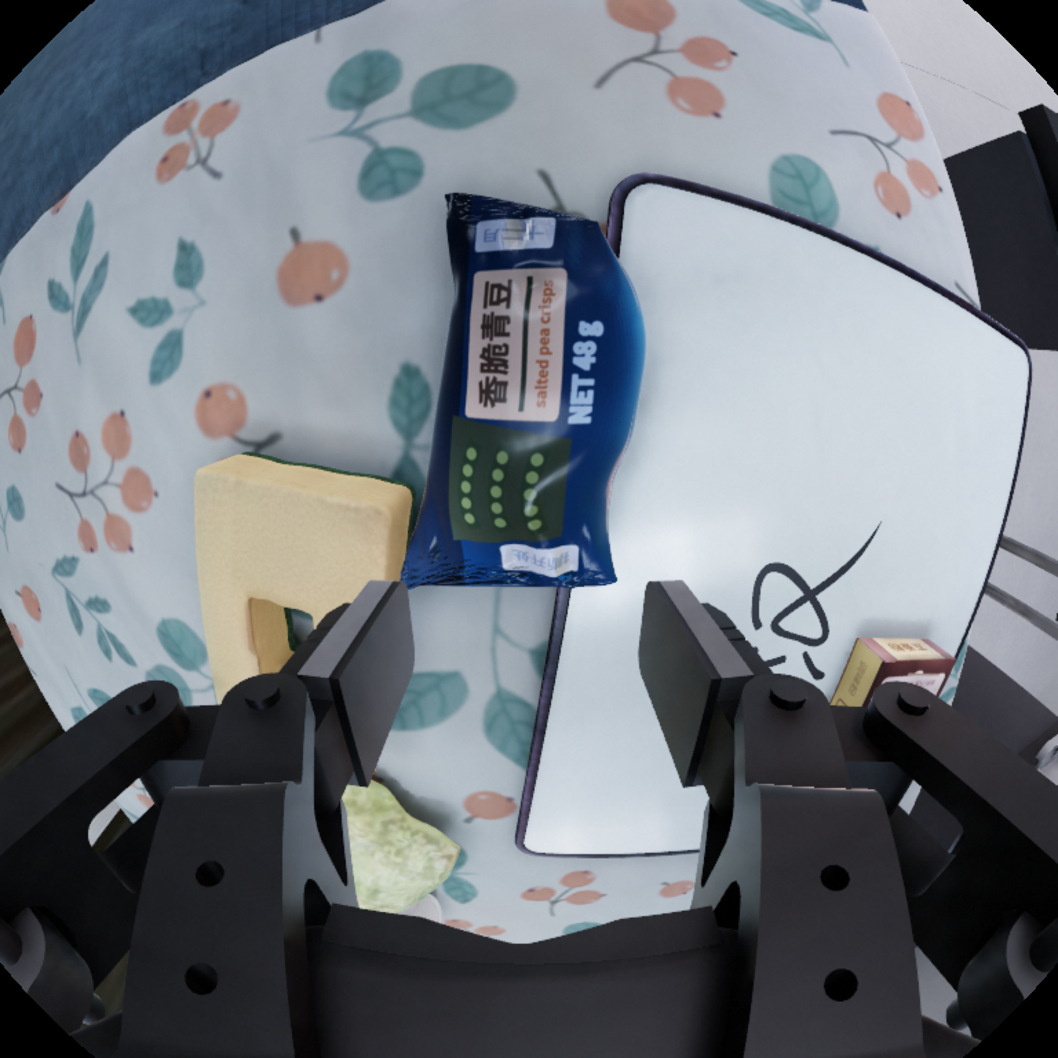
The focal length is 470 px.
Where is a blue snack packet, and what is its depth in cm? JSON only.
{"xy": [547, 390], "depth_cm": 11.4}
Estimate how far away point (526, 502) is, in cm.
12.0
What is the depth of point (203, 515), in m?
0.12
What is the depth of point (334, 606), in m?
0.13
